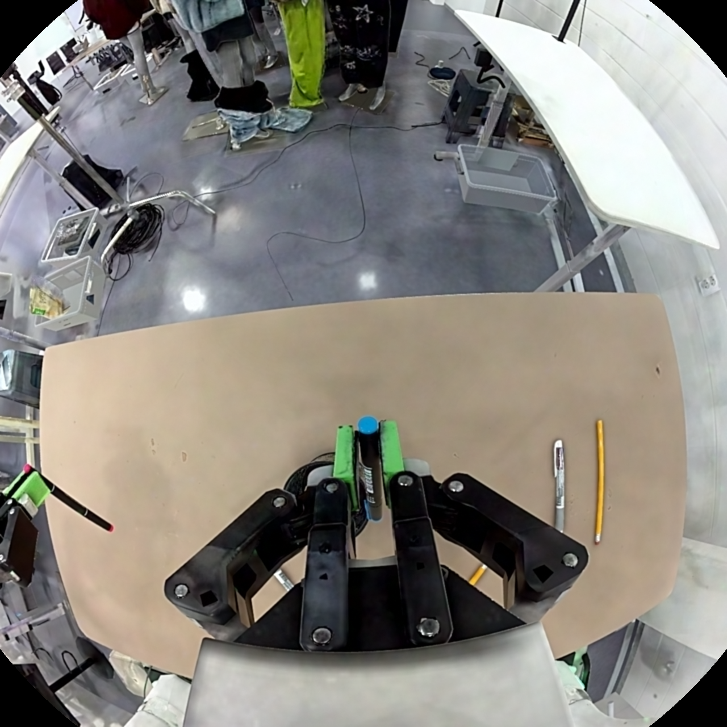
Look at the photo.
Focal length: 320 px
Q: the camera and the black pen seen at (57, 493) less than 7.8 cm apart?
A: No.
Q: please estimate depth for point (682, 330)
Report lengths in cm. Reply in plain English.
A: The camera is 99.9 cm from point (682, 330).
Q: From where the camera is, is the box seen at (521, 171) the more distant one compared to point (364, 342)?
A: Yes.
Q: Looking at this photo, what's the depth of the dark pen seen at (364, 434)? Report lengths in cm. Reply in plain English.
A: I'd estimate 14.0 cm.
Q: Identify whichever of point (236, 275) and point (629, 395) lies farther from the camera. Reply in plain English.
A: It's point (236, 275).
